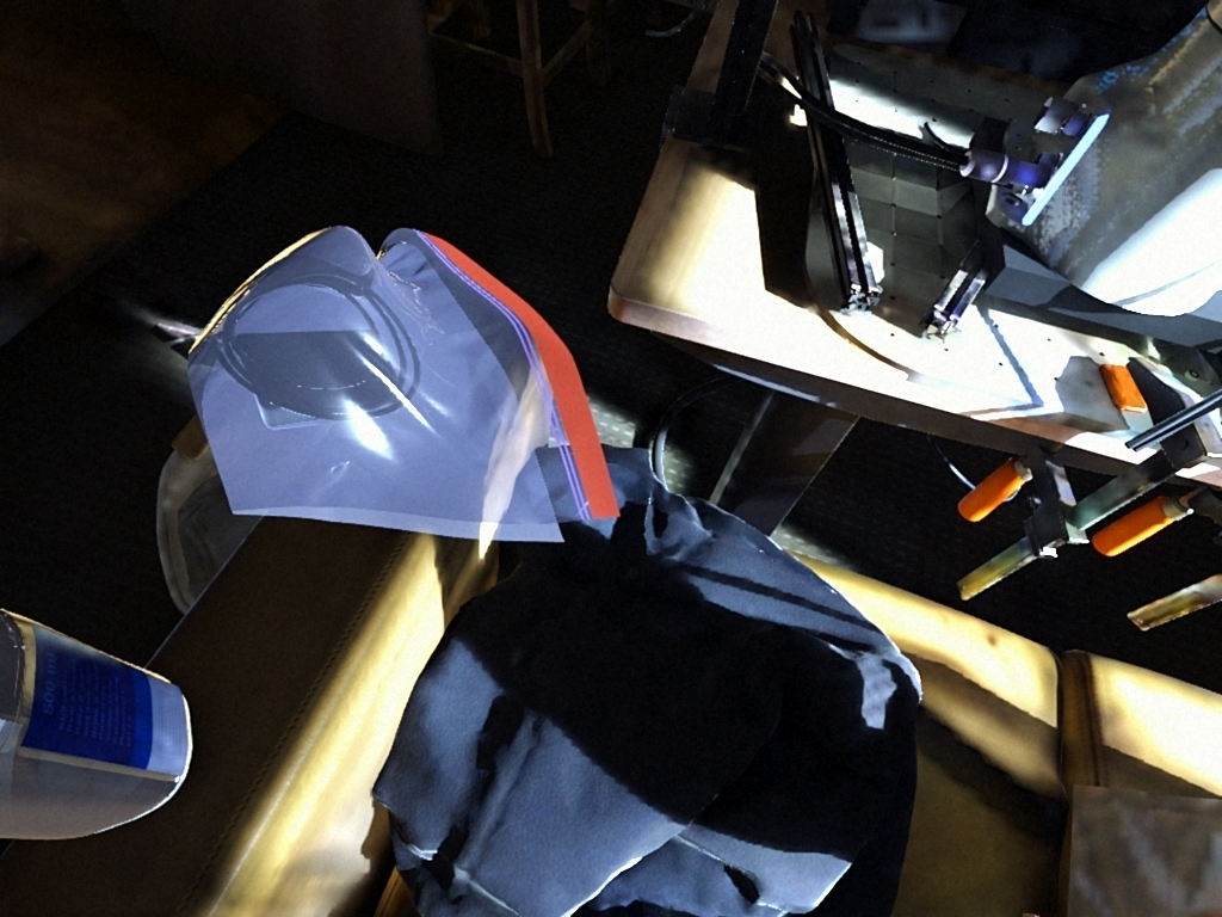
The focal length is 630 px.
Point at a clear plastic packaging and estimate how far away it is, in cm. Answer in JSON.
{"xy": [301, 419], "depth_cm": 32.6}
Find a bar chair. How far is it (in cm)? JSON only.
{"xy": [526, 29], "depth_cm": 149.8}
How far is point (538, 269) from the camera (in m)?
1.525
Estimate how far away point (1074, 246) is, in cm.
43.1
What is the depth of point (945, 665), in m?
0.631
